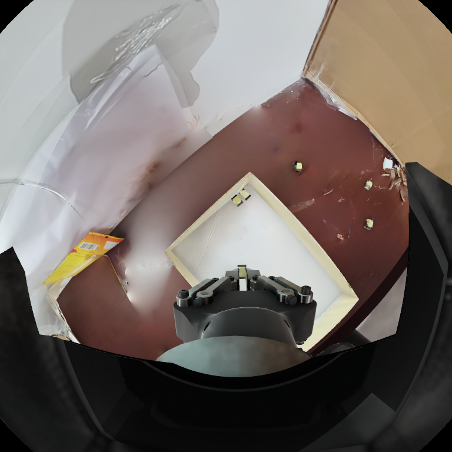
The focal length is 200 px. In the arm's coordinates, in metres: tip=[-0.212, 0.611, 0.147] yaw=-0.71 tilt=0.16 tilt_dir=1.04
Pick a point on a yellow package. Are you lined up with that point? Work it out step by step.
Yellow package: pixel (100, 244)
Going straight down, the gripper lands at: (242, 262)
Error right in the picture: about -0.225 m
Error up in the picture: about 0.030 m
Picture right, in the arm's axes = (cos(yaw), sin(yaw)) = (cos(-0.71), sin(-0.71)) = (0.758, -0.652)
Picture up, in the arm's axes = (-sin(yaw), cos(yaw)) = (0.652, 0.758)
Move = error right * picture right + error up * picture up = -0.225 * (0.758, -0.652) + 0.030 * (0.652, 0.758) = (-0.151, 0.169) m
New position = tip + move = (-0.212, 0.611) + (-0.151, 0.169) = (-0.363, 0.780) m
Length of the move = sqrt((-0.151)^2 + 0.169^2) = 0.227 m
Lined up (within 0.02 m)? 0.227 >= 0.02, so no
